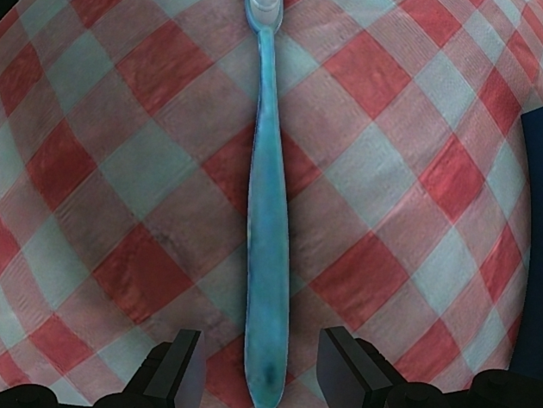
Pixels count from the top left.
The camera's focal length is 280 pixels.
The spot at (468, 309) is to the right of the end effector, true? yes
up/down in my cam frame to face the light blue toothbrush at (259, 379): down
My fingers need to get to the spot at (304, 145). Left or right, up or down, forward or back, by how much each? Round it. right: 0.02 m, up: 0.07 m, forward: 0.02 m
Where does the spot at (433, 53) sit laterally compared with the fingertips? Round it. right: 0.09 m
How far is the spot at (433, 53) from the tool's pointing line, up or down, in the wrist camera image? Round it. up: 0.12 m
